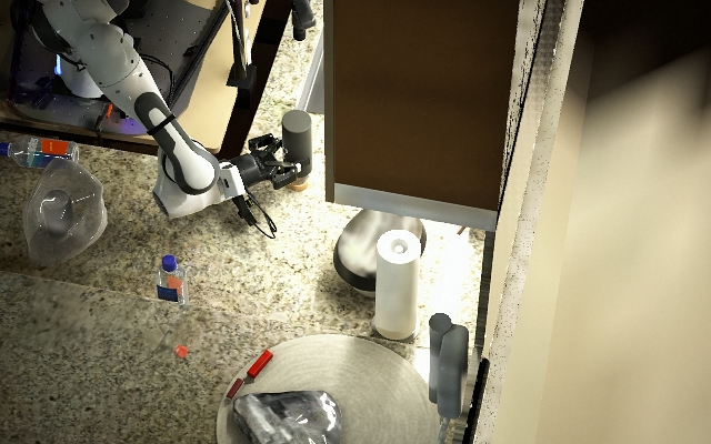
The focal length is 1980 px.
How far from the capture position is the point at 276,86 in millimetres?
4751

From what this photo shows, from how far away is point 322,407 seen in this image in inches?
157.92

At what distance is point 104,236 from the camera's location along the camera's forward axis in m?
4.462

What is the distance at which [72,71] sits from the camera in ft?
15.422

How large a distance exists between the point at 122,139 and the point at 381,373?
40.10 inches

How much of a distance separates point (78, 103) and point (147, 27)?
296mm

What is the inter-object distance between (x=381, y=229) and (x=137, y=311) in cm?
56.0

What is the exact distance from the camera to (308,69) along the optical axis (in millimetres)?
4809

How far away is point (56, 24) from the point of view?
13.651ft

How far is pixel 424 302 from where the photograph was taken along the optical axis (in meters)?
4.357

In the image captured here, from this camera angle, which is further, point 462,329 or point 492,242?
point 492,242

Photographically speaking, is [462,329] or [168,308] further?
[168,308]

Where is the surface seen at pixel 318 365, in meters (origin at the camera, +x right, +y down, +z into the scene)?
(-0.077, 0.298, 4.104)

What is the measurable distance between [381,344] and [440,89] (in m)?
0.855

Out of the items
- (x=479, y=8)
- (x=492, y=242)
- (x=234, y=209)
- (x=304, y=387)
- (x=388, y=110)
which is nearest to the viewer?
(x=479, y=8)

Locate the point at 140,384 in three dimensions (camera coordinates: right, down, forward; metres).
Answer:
(-0.443, 0.335, 4.077)

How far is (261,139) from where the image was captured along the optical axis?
4.462 metres
